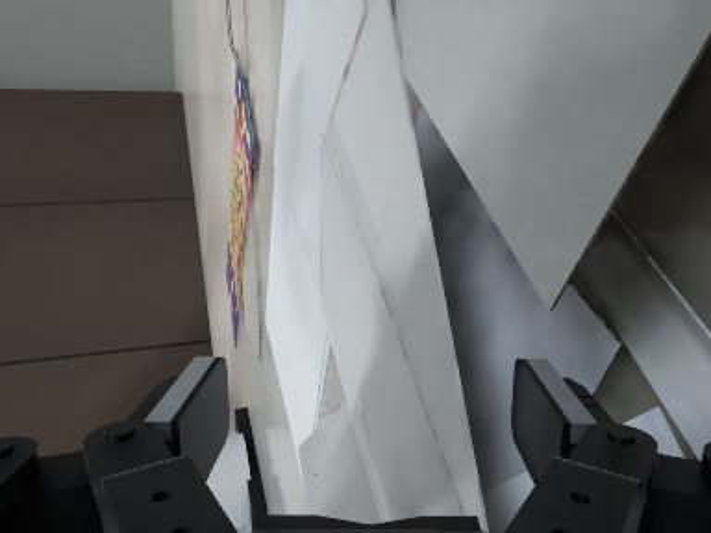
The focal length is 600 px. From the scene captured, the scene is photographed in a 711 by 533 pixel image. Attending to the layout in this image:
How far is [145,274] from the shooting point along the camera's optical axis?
168.0 centimetres

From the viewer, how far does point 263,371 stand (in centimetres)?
70.0

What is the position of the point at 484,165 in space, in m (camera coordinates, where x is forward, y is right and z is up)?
(0.124, 0.027, 0.021)

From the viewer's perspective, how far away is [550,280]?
0.104 meters

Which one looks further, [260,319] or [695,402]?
[260,319]

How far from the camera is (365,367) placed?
25.3 centimetres

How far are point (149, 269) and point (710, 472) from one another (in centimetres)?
171.5

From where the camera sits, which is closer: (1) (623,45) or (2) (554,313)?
(1) (623,45)

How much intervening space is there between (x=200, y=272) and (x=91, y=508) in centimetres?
166.4

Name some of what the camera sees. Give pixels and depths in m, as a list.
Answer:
- colourful printed card (247, 143): 0.634 m

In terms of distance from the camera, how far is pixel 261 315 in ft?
2.231

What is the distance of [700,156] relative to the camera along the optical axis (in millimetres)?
112

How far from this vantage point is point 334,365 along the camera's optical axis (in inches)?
15.24

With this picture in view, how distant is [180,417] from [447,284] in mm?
122

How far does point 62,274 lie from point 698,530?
1746 millimetres

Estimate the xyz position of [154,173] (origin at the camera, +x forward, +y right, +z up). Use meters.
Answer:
(1.896, -0.626, 0.291)

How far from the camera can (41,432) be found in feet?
4.559

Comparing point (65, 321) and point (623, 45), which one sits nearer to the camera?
point (623, 45)
